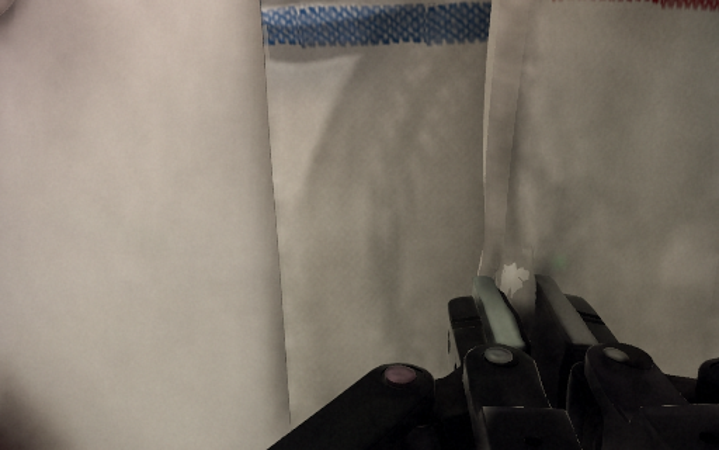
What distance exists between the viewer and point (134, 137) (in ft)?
0.664

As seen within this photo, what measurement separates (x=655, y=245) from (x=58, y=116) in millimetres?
173

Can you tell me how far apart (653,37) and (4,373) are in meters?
0.218

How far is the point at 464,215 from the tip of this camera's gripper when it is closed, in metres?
0.043

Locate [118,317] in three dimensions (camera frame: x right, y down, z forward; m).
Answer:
(-0.077, 0.029, 0.221)

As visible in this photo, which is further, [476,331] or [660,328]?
[660,328]

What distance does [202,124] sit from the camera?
0.201 metres

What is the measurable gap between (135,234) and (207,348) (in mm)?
43

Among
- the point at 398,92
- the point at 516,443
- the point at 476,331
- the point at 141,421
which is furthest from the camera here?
the point at 141,421

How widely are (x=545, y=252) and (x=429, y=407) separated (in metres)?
0.064

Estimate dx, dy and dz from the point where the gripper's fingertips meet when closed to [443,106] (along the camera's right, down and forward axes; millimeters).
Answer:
(-12, -55, 25)

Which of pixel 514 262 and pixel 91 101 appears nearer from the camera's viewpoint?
pixel 514 262

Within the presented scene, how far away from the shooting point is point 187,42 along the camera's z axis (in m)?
0.194

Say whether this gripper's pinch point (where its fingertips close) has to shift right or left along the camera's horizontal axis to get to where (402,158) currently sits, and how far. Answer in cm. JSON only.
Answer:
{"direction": "left", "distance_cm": 2.3}

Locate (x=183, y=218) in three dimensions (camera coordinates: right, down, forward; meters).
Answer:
(-0.053, -0.002, 0.210)

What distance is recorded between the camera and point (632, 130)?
0.568 ft

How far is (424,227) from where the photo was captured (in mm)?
205

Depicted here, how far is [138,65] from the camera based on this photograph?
0.196 metres

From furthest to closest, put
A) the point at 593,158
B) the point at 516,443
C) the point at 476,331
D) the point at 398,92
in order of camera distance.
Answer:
the point at 398,92
the point at 593,158
the point at 476,331
the point at 516,443

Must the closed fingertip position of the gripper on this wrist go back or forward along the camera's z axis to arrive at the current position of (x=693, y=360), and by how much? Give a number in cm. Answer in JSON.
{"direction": "forward", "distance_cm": 4.1}

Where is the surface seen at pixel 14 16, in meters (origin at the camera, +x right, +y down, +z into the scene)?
(-0.096, -0.058, 0.192)

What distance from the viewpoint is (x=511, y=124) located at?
0.515 feet

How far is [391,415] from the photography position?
4.25 inches

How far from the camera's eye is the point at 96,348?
22.4 cm

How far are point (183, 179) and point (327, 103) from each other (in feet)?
0.165

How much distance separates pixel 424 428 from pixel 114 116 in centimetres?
13.5

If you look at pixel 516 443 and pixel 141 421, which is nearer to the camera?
pixel 516 443
